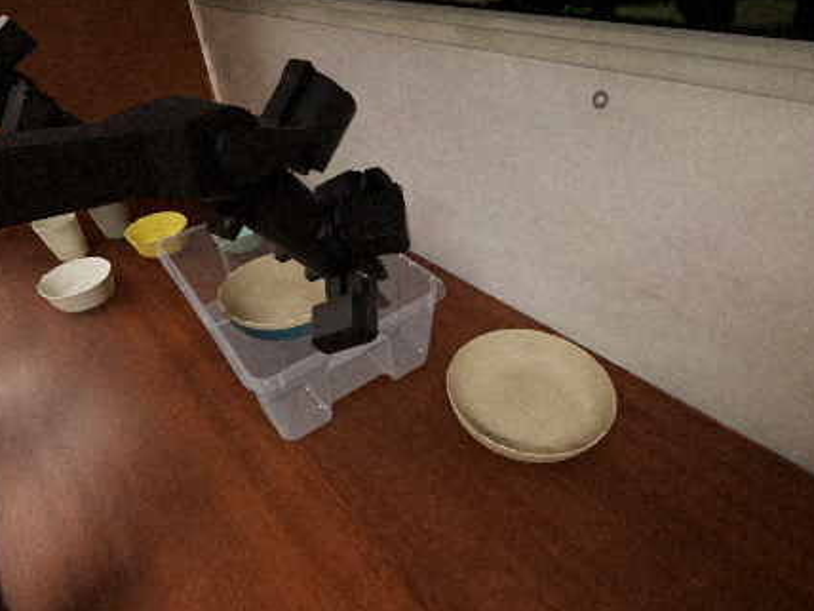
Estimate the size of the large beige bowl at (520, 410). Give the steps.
True size ≈ 19.9 cm
Opposite edges: (449, 395), (616, 395)
Size in the image = 616 - 449 = 167 px
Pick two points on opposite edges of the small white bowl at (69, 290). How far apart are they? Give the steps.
True size ≈ 12.6 cm
Opposite edges: (46, 296), (111, 274)
Size in the image = √((111 - 46)² + (296 - 274)²) = 69 px
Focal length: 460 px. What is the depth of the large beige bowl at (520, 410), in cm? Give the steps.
Distance = focal length · true size / size in the image = 460 · 19.9 / 167 = 54.8 cm
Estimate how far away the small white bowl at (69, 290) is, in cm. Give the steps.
Distance = focal length · true size / size in the image = 460 · 12.6 / 69 = 84.0 cm
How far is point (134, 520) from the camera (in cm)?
52.0
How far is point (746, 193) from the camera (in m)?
0.434
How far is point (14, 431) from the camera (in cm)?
62.4
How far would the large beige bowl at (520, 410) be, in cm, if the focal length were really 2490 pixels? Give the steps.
Distance = focal length · true size / size in the image = 2490 · 19.9 / 167 = 296.7 cm
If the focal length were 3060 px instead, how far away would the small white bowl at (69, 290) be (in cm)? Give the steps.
Distance = focal length · true size / size in the image = 3060 · 12.6 / 69 = 558.8 cm
